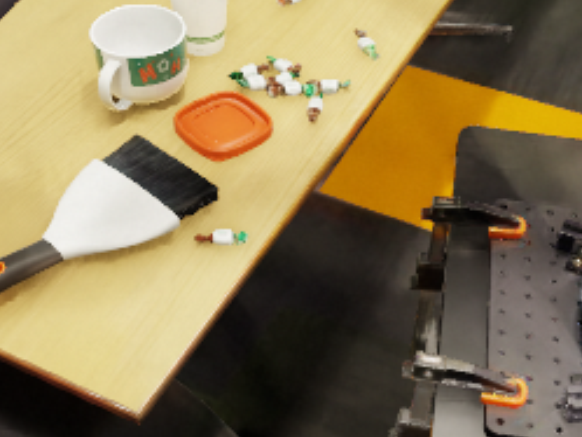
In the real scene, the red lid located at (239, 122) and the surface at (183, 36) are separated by 127 mm, point to point.
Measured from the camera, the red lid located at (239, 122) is 1120 mm away.
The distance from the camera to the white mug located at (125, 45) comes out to 1188 mm.
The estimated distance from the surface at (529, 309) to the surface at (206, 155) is 456 mm.
